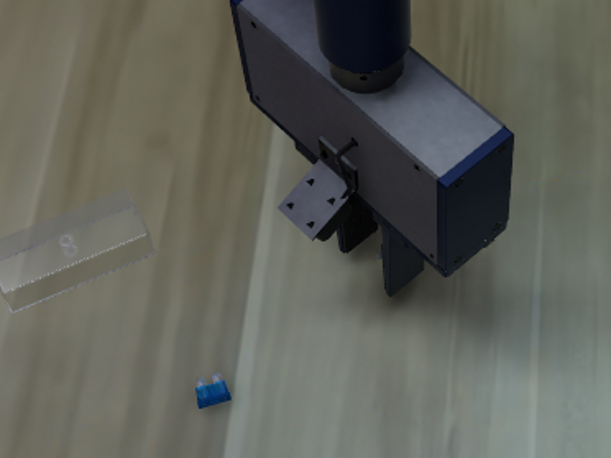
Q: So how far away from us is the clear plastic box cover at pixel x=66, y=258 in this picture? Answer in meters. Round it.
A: About 0.85 m
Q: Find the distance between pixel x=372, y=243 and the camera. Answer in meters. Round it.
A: About 0.86 m
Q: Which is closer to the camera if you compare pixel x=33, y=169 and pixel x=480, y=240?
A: Pixel x=480, y=240
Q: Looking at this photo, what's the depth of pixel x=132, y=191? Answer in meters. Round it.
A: About 0.90 m
